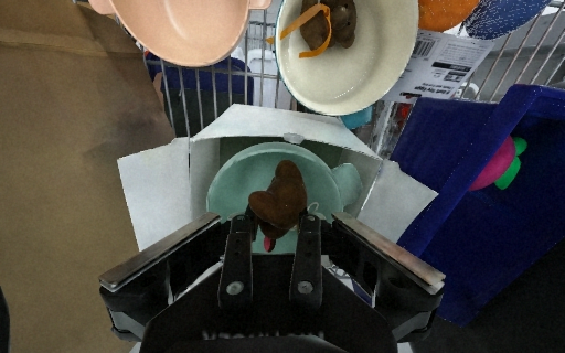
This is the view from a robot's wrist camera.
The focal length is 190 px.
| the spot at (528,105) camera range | 4.9 inches |
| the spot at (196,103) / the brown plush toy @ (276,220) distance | 23.2 inches |
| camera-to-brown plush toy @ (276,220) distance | 5.1 inches |
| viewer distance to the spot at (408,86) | 9.1 inches |
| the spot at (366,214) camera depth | 6.4 inches |
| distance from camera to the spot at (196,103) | 23.3 inches |
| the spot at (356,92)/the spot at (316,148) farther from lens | The spot at (356,92) |
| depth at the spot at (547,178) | 7.5 inches |
